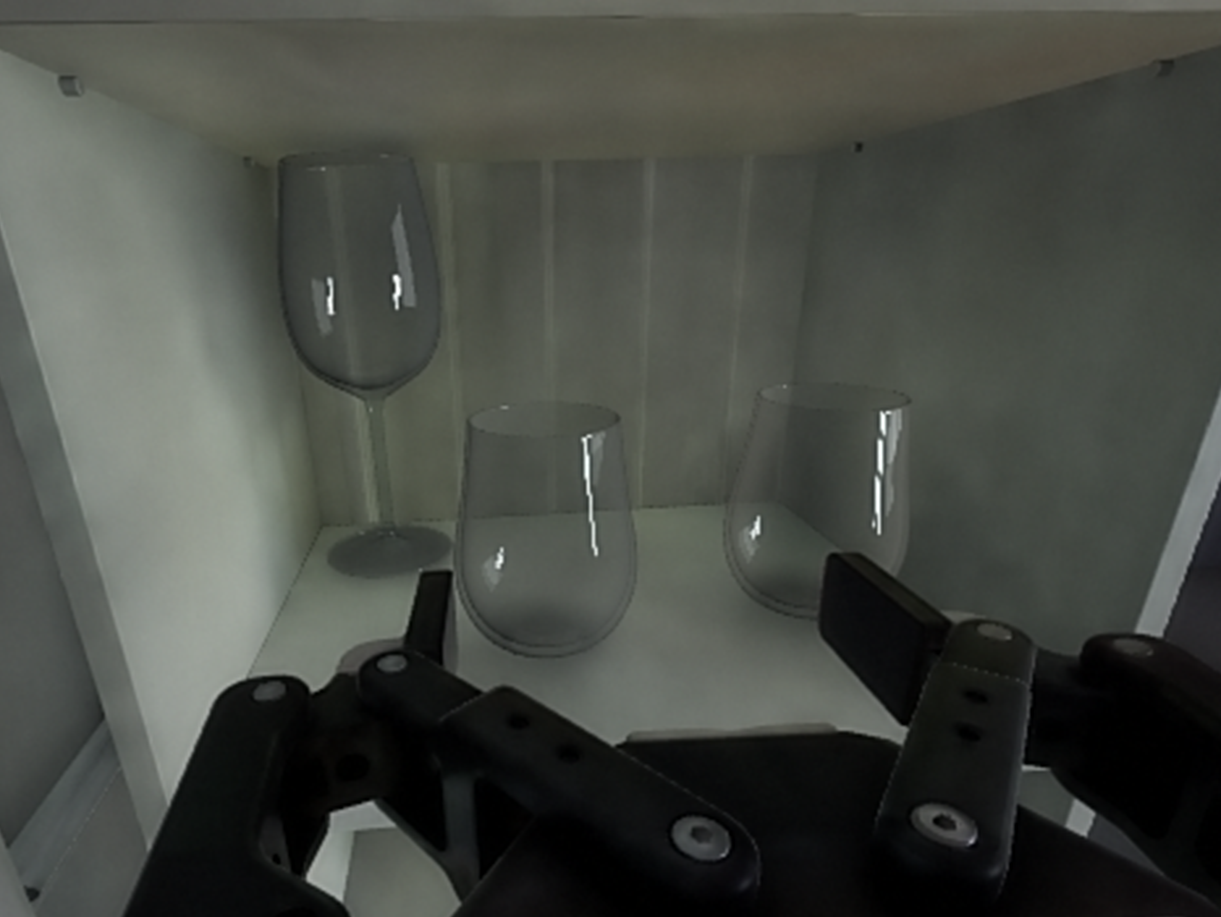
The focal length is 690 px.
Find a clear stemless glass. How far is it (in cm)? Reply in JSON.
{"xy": [554, 598], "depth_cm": 29.8}
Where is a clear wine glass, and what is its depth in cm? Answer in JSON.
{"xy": [381, 313], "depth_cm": 36.2}
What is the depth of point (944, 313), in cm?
33.5
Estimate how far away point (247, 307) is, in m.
0.363
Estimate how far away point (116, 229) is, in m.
0.229
